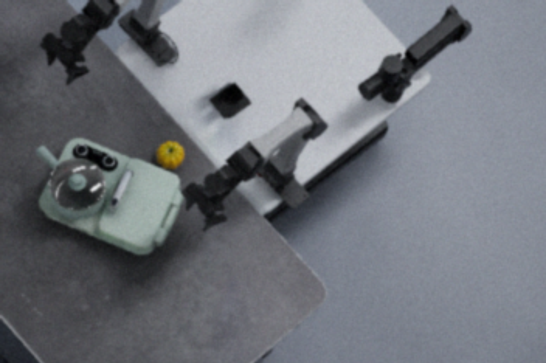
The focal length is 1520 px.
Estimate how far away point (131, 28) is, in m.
4.66
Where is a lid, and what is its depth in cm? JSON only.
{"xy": [72, 176], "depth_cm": 432.9}
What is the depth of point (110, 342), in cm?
436.6
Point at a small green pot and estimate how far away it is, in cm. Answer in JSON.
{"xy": [96, 207], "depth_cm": 437.6}
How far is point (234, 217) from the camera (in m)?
4.55
